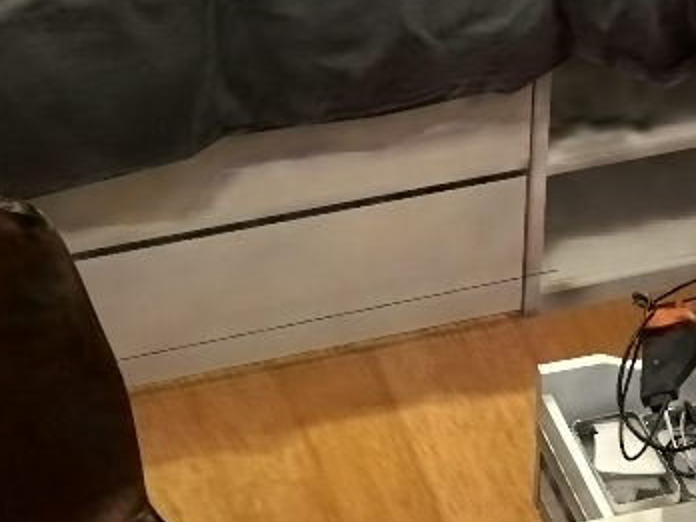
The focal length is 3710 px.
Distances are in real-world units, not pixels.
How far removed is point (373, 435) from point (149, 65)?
67.6 centimetres

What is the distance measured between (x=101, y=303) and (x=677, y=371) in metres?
1.482

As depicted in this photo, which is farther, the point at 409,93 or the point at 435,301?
the point at 435,301

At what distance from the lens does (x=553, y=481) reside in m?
4.302

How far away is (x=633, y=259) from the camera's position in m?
5.452

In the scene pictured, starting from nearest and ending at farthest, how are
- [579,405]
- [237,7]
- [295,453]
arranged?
[579,405], [237,7], [295,453]

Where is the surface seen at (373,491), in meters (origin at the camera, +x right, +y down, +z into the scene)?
(0.034, 0.317, 5.112)

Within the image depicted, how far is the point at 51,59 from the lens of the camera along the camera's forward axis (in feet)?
15.830

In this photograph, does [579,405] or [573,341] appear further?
[573,341]

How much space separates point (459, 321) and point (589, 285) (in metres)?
0.201

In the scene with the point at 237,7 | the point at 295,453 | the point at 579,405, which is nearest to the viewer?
the point at 579,405

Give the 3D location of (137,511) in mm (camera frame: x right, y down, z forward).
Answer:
(-248, 294, 4355)

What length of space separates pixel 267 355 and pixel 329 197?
281mm

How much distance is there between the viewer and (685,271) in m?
5.445

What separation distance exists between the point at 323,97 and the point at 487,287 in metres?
0.510

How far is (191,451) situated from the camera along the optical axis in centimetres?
517.4

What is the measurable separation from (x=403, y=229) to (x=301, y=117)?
0.324 meters

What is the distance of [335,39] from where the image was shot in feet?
16.204

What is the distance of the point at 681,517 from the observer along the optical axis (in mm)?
3974

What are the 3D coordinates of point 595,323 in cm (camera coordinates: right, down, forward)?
(36.0, 9.0, 539.5)

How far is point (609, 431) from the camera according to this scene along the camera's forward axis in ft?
14.051

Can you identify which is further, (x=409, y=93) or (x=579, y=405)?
(x=409, y=93)

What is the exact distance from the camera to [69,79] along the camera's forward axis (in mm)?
4840
